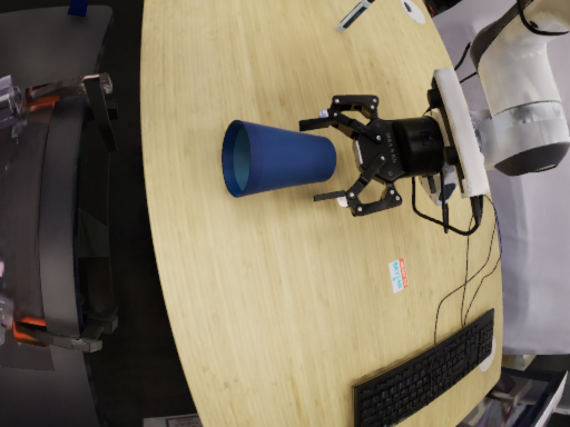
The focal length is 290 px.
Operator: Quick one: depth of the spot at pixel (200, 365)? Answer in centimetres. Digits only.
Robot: 30.5
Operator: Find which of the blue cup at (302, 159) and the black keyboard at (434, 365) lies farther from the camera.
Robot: black keyboard
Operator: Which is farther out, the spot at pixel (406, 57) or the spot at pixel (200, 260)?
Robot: spot at pixel (406, 57)
